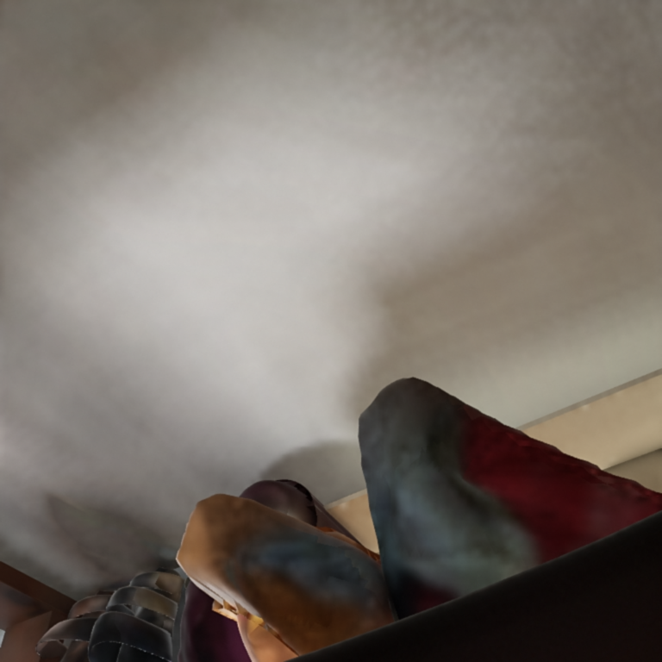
Is the sandal located at <154, 623> more distant from the camera than 200 centimeters?
no
How far does the camera sit from the spot at pixel <570, 22>? Use a full sentence.
The spot at pixel <570, 22> lies at roughly 53.1 centimeters from the camera.
Next, the distance between the spot at pixel <370, 398> and the sandal located at <154, 623>. Use a full sentence.
Measured point to point, the spot at pixel <370, 398> and the sandal located at <154, 623> are 36.9 centimeters apart.
For the spot at pixel <575, 400> and the spot at pixel <213, 235>, whose distance to the camera is larger? Use a full sentence.
Of the spot at pixel <575, 400> and the spot at pixel <213, 235>, the camera is farther from the spot at pixel <575, 400>.
Compute the depth of the spot at pixel <234, 419> in camera coordinates. Use a full sentence.
The camera depth at the spot at pixel <234, 419> is 81.1 centimeters.
